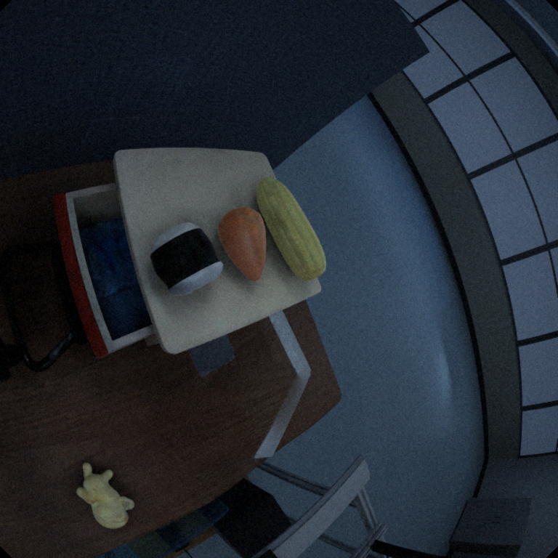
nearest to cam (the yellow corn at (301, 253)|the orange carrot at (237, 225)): orange carrot
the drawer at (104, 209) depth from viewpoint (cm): 18
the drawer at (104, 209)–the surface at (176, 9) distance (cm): 17
